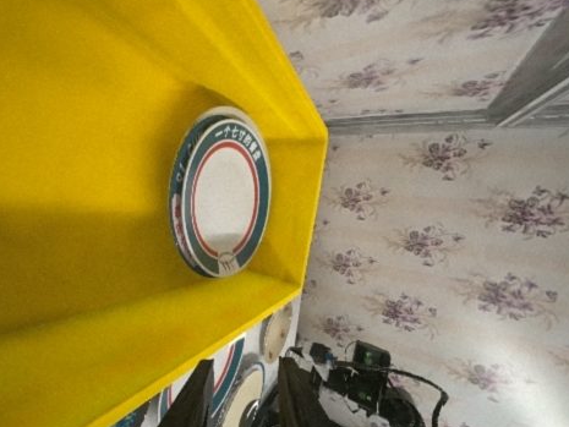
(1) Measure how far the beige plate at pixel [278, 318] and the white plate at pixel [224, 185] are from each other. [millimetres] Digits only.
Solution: 415
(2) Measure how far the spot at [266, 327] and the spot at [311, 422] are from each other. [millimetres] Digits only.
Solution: 505
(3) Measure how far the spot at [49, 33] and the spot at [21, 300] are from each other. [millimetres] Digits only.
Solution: 165
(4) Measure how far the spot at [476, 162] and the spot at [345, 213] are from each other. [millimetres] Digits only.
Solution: 319
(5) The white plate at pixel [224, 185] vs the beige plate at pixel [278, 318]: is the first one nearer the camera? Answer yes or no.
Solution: yes
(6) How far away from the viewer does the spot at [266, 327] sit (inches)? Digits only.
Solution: 20.2
